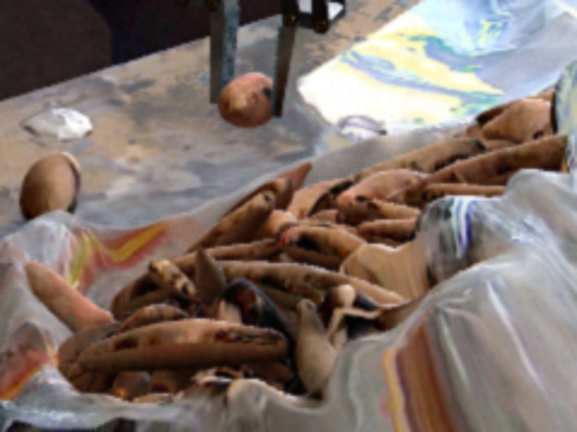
how much further back is the sweet potato seen at <240, 102> compared to the point at <491, 281>
Give it in meters.
0.33m
How far away does the point at <457, 387> sit from the point where this was shot in meters?
1.91m
Measure the sweet potato seen at <240, 102> to the point at <184, 271>, straight line. Give it in meters.
0.17m
So how far away from us is the point at <184, 271> in this picture in meters?
2.14m
Estimate the true distance between the point at <457, 387> and the point at <54, 126>. Give it in meters.
0.73m
Could you estimate how far the point at <54, 126> is from the camera in meters?
2.58m
The point at <491, 281> and the point at <520, 252>: distance in meters?
0.05m
How far back from the lens is the point at <25, 341> in meters?
2.16m
